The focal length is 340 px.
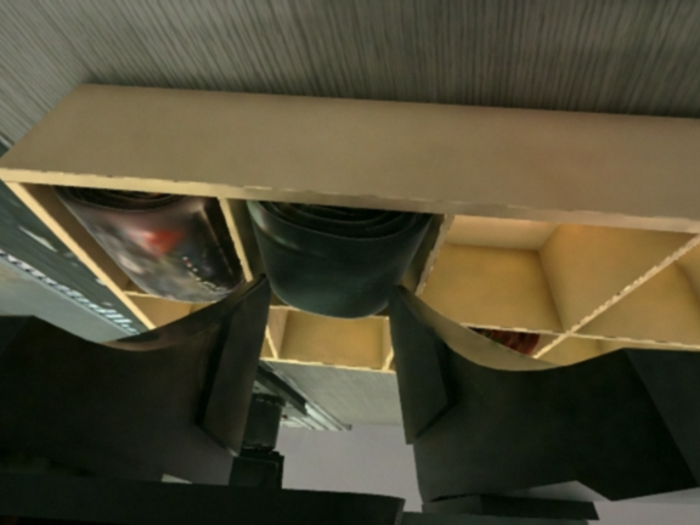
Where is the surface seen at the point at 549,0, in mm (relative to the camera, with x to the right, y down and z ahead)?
(62, -82, 111)

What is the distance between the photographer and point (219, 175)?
10.7cm

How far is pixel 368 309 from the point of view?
0.156 metres

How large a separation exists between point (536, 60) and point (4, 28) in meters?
0.199

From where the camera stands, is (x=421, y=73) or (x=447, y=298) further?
(x=447, y=298)

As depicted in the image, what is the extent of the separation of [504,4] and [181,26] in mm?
111

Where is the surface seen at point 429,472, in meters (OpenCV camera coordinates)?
(0.022, 0.060, 0.099)

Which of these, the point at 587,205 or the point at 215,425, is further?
the point at 587,205

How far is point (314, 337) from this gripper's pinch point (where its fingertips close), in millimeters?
113

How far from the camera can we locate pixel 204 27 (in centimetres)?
11.9

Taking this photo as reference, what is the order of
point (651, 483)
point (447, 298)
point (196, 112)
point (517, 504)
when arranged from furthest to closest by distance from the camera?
point (447, 298), point (196, 112), point (517, 504), point (651, 483)

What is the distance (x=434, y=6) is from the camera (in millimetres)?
113

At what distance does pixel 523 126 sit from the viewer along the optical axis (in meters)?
0.131

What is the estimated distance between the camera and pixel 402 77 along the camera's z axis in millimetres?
131

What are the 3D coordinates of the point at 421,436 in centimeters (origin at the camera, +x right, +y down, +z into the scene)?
(2.1, 5.4, 10.7)

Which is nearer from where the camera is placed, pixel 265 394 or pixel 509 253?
pixel 509 253

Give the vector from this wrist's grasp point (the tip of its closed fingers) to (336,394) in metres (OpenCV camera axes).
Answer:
(-0.013, 0.189, 0.359)

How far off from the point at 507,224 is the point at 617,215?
78 millimetres

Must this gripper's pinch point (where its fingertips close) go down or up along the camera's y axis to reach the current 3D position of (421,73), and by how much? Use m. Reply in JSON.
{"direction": "up", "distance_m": 0.077}

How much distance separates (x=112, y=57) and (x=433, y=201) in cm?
13.7

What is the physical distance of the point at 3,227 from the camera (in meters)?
0.214

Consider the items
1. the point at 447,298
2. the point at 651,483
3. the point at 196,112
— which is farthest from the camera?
the point at 447,298

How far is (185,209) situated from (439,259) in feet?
0.437

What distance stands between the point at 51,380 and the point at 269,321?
0.509ft

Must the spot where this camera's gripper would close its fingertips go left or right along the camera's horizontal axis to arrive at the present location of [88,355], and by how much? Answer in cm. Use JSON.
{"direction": "left", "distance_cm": 2.5}

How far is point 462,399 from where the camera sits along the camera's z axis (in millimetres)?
76

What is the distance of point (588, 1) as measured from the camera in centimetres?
11.1
